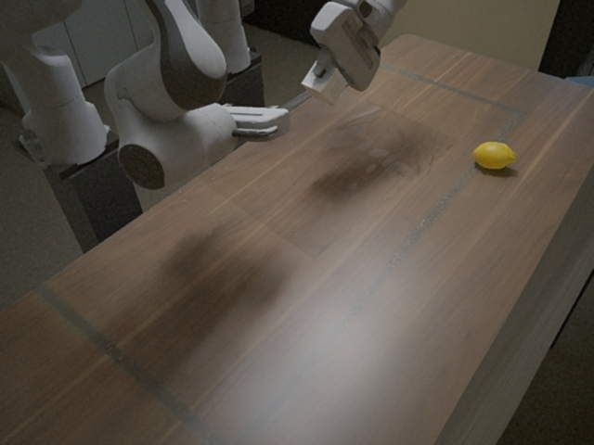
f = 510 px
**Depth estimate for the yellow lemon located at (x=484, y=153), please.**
The yellow lemon located at (x=484, y=153) sits about 108.2 cm away.

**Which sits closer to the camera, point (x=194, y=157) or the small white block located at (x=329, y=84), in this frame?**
Point (x=194, y=157) is in front.

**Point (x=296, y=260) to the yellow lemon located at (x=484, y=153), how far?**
About 46.8 cm, straight-line.

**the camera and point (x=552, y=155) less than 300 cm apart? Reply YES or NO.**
YES.

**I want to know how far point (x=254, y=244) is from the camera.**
It's 97.9 cm away.

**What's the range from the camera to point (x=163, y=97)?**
Around 64.7 cm.

